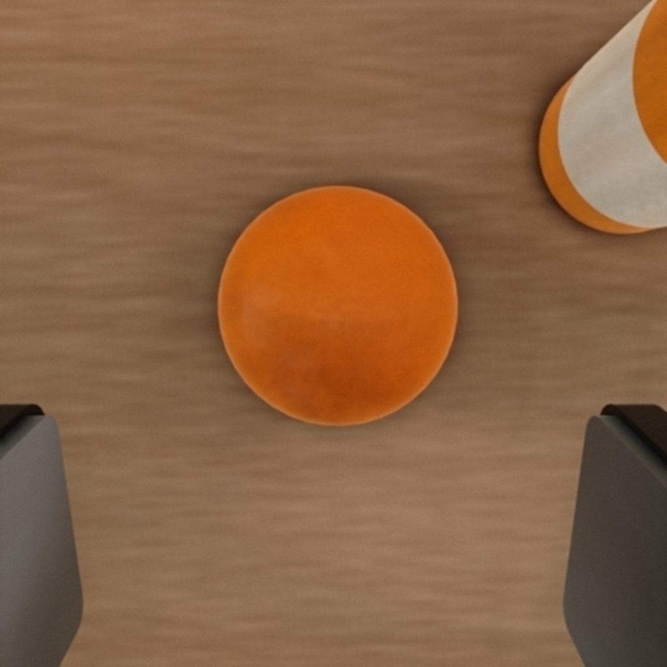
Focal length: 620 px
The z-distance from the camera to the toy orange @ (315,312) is 10.7 cm.
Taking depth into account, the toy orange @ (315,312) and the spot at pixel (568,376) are 8.1 cm apart.
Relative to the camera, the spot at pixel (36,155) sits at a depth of 15.4 cm.
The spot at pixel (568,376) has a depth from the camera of 15.6 cm.
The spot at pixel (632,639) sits 6.2 cm from the camera.
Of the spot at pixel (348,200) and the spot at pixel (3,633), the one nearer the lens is the spot at pixel (3,633).
